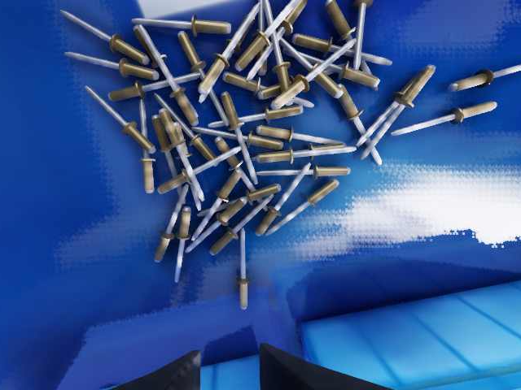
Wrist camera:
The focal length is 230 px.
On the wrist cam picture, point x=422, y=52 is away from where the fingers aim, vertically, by 0.124 metres up.
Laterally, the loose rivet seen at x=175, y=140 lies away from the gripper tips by 0.022 metres left.
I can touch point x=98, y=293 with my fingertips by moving 0.070 metres left, 0.011 metres up and 0.042 metres forward.
